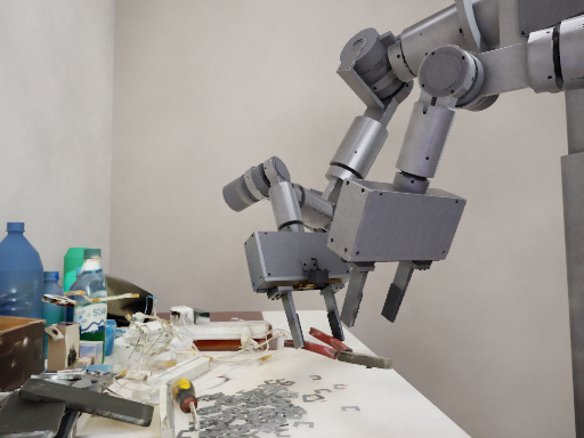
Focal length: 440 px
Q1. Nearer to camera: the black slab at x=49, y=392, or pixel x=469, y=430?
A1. the black slab at x=49, y=392

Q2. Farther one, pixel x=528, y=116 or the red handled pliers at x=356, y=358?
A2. pixel x=528, y=116

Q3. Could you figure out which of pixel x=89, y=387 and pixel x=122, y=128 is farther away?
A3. pixel x=122, y=128

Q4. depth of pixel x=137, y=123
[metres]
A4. 1.71m

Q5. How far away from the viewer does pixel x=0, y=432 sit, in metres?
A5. 0.45m

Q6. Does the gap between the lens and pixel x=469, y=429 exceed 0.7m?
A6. yes

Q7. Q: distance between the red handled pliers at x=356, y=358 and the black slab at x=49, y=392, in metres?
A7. 0.39m

